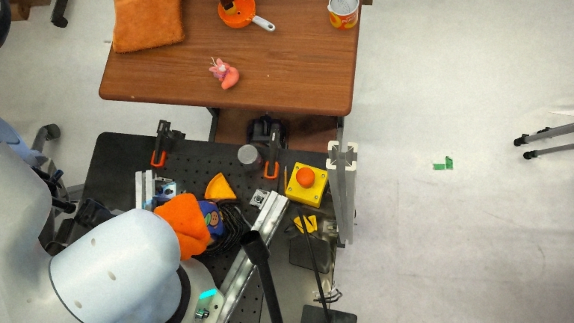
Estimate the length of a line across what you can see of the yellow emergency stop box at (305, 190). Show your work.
Real size ≈ 8.4 cm
Edges: (301, 204), (313, 167)
Size in pixels = sqrt((313 - 301)^2 + (204 - 167)^2) = 39 px
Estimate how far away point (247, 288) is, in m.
0.896
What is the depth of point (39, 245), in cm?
53.6
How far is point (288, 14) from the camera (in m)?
1.038
